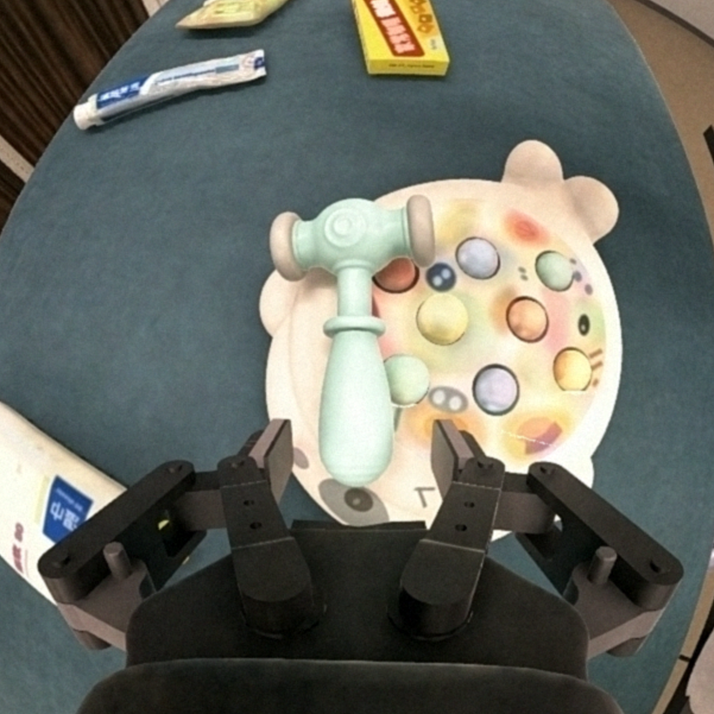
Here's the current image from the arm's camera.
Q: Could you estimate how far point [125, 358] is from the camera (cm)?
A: about 22.9 cm
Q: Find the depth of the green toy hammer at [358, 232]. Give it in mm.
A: about 151 mm
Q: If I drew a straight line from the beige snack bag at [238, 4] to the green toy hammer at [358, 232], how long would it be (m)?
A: about 0.375 m
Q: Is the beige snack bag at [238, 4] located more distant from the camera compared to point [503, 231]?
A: yes
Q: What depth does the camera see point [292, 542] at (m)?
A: about 0.063 m
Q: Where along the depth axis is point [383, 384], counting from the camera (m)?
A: about 0.150 m
